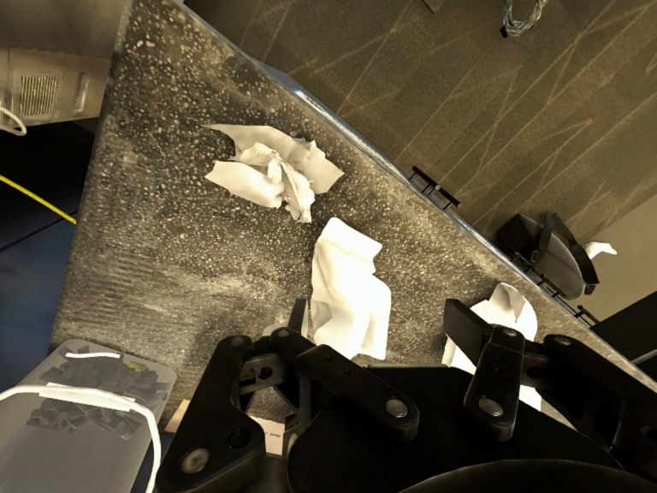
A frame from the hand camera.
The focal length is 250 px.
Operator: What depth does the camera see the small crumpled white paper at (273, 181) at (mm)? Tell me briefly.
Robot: Depth: 174 mm.
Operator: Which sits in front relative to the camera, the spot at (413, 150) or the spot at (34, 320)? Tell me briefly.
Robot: The spot at (34, 320), I think.
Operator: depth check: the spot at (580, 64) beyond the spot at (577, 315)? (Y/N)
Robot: Y
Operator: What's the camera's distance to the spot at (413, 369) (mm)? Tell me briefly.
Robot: I'd say 92 mm.
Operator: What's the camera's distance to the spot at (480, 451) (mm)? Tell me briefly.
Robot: Its depth is about 63 mm.
